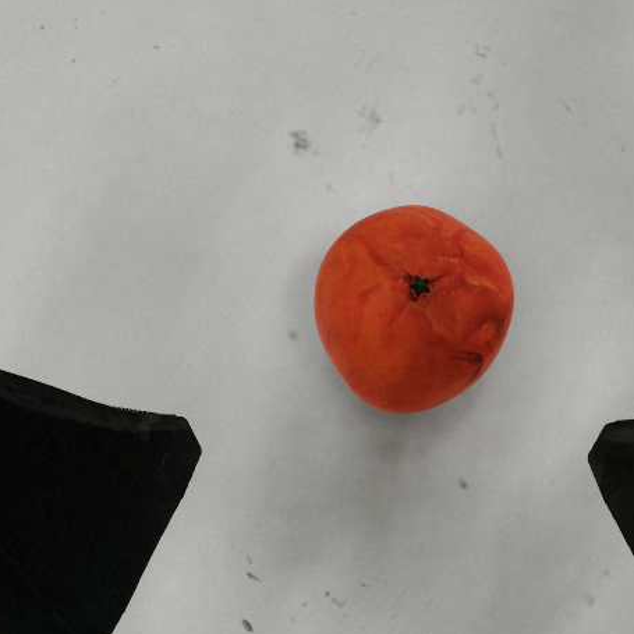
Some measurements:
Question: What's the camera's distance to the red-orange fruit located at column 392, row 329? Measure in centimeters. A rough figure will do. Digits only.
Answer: 12

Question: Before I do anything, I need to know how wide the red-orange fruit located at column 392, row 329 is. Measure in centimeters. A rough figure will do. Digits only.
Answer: 6

